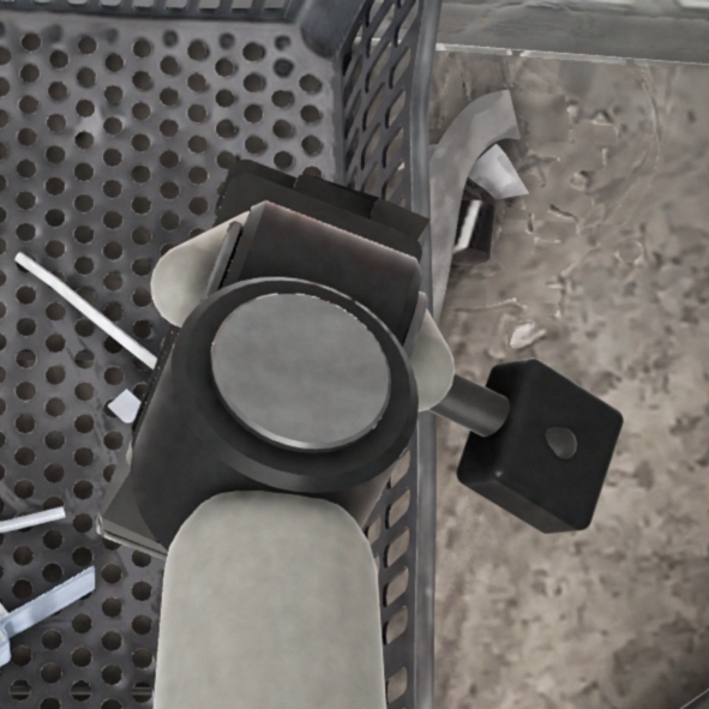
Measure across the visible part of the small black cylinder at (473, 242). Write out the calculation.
Real span: about 3.1 cm
Edge pixels: (470, 266), (480, 200)
Span in pixels = sqrt((480 - 470)^2 + (266 - 200)^2) = 67 px
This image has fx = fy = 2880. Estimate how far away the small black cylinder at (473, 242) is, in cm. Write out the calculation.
Distance from the camera = focal length * real span / span in pixels = 2880 * 3.1 / 67 = 133.3 cm
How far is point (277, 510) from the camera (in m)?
0.700
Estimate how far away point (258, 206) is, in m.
0.783
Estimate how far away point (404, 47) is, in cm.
115.8
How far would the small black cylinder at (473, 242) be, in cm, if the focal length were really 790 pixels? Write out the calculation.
Distance from the camera = focal length * real span / span in pixels = 790 * 3.1 / 67 = 36.6 cm
